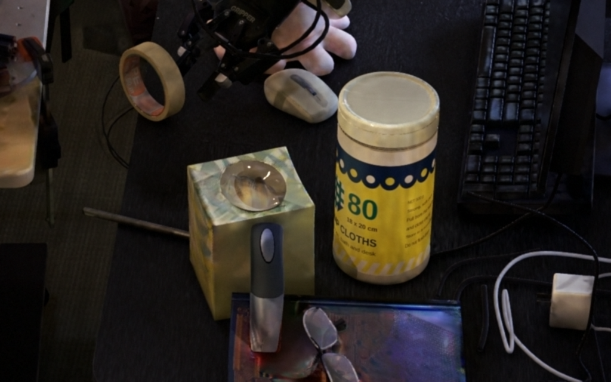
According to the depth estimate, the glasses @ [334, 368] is 2.26m from the camera.
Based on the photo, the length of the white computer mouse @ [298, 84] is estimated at 0.09m.
